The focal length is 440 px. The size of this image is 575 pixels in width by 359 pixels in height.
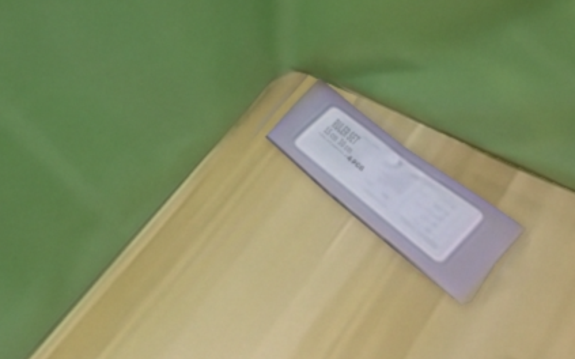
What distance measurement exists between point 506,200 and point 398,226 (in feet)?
0.307

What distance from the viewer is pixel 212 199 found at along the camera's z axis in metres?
0.429

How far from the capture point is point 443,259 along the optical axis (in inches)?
14.79

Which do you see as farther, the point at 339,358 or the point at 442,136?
the point at 442,136

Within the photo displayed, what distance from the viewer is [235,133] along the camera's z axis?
1.522 ft

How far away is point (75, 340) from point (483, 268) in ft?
1.148

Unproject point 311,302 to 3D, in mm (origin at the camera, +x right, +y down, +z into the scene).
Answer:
(19, 102, 373)

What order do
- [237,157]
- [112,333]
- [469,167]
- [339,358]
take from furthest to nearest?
[237,157] > [469,167] > [112,333] > [339,358]

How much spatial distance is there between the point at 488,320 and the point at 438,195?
10.6 cm

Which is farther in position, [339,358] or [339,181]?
[339,181]

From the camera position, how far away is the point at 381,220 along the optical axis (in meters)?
0.396

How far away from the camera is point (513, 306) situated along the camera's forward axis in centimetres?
35.7

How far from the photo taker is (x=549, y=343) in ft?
1.125

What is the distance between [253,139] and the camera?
1.502ft

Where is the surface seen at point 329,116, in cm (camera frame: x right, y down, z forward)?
(4.2, -6.5, 45.2)

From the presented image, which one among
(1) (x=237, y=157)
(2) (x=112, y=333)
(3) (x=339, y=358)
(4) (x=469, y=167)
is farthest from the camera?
(1) (x=237, y=157)

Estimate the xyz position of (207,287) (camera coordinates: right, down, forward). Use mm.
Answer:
(-72, 96, 388)

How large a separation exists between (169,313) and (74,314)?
0.092 m

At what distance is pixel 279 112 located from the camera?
18.54 inches

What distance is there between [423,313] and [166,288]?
21.7 cm

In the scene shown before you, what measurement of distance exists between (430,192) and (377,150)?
2.42 inches

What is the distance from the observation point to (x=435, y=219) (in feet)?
1.286

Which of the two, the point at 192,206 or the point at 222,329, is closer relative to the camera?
the point at 222,329
